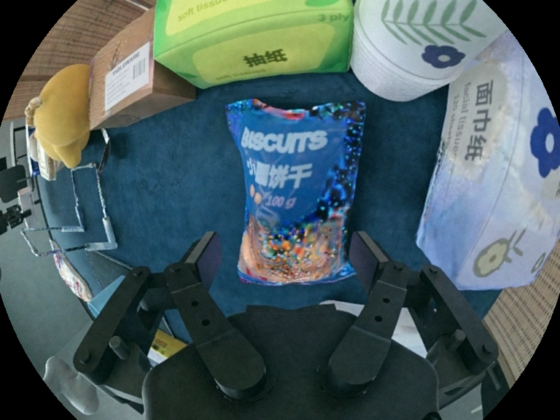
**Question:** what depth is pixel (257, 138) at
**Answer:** Somewhere near 131 millimeters.

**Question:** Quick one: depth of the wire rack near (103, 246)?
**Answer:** About 244 millimeters from the camera.

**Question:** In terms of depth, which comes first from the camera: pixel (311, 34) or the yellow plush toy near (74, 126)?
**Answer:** Pixel (311, 34) is closer.

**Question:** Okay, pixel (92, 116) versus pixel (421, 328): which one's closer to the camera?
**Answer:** Pixel (421, 328) is closer to the camera.

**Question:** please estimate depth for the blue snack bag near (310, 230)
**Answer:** Maybe 139 millimeters.

